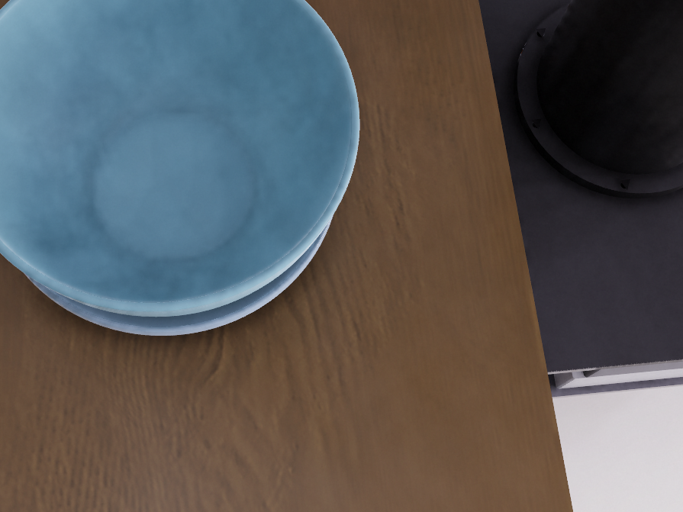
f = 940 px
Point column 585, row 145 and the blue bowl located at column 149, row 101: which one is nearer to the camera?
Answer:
It looks like the blue bowl located at column 149, row 101 is nearer.
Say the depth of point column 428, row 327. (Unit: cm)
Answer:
Depth: 38.7 centimetres.
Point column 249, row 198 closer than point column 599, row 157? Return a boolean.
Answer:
true
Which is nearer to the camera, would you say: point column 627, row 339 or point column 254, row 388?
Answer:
Pretty sure it's point column 254, row 388.
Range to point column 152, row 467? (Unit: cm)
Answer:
That's 36.1 centimetres.
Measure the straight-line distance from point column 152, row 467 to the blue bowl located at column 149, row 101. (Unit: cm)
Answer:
It's about 15.1 centimetres.
